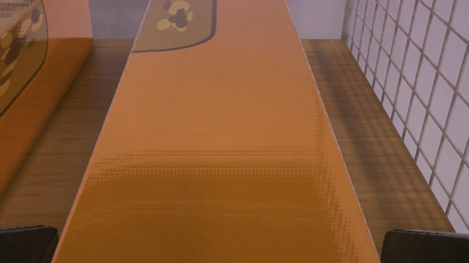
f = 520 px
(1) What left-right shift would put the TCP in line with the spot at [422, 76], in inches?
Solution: I'd say 5.2 inches to the right.
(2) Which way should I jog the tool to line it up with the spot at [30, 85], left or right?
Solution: From what I can see, left.
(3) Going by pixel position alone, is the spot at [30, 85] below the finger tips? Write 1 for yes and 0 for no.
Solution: 0.
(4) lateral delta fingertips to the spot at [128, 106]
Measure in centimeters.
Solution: For the spot at [128, 106]: 1.6 centimeters to the left.
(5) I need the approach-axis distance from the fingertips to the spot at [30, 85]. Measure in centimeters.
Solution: It's 7.2 centimeters.
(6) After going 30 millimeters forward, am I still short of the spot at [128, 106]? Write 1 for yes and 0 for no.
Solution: 0
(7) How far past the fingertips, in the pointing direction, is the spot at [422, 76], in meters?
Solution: Still 0.235 meters.
